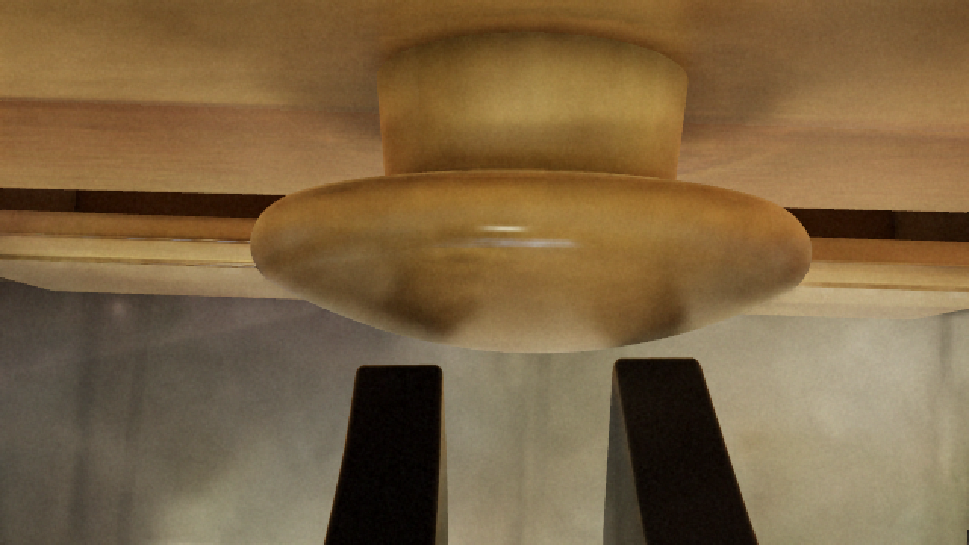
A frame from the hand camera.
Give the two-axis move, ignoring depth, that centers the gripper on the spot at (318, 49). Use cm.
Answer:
left by 1.7 centimeters and up by 3.5 centimeters
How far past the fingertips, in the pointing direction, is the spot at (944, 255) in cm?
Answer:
approx. 32.0 centimeters
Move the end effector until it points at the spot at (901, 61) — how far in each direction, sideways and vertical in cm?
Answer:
right by 2.9 centimeters and up by 3.4 centimeters
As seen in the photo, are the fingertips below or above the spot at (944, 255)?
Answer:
below
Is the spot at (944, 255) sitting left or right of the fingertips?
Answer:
right
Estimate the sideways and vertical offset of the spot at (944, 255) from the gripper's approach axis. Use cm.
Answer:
right by 18.4 centimeters and down by 12.9 centimeters
